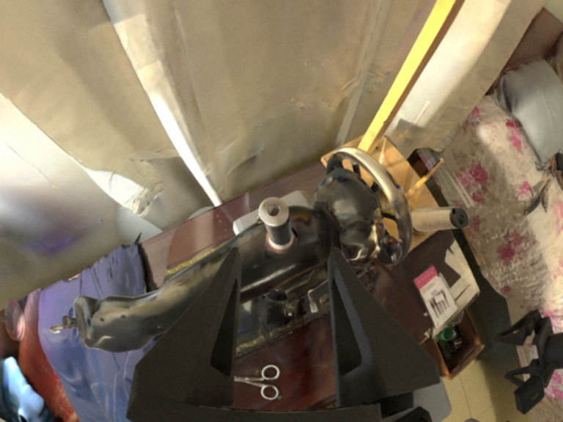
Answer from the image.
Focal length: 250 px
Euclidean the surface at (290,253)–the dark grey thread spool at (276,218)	7.1 cm
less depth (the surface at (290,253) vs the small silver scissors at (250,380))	The surface at (290,253)
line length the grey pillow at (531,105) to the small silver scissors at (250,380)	113.3 cm
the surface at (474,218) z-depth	74.8 cm
